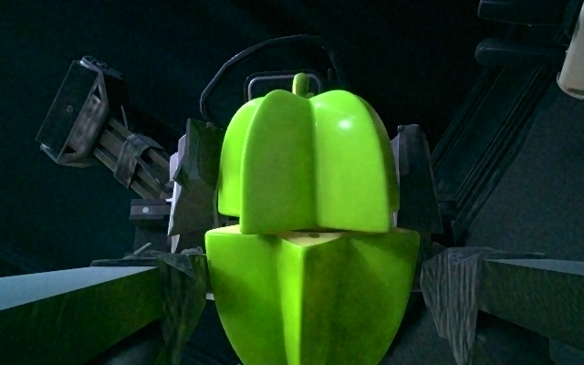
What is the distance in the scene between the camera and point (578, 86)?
0.27 m

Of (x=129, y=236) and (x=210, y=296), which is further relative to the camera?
(x=129, y=236)

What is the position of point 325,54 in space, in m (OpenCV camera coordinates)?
(0.052, -0.198, 0.687)

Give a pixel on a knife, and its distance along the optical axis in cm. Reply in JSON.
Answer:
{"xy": [507, 54], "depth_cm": 28.5}

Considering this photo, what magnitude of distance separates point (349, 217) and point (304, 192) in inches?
0.44

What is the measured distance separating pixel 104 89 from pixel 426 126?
490mm

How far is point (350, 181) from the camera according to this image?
0.09 m

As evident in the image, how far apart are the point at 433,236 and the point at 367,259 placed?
0.12 m

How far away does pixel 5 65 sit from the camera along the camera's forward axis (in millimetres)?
698

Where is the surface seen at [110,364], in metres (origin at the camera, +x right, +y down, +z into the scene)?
(-0.032, 0.032, 0.078)

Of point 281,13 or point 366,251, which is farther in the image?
point 281,13

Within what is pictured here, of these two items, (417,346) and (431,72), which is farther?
(431,72)

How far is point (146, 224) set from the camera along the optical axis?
0.671 ft

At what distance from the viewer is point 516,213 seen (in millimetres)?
437

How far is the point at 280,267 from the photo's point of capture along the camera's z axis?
0.10 metres

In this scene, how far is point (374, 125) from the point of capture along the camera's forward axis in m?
0.09

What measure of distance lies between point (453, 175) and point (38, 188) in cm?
63.9

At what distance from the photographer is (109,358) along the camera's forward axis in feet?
0.26
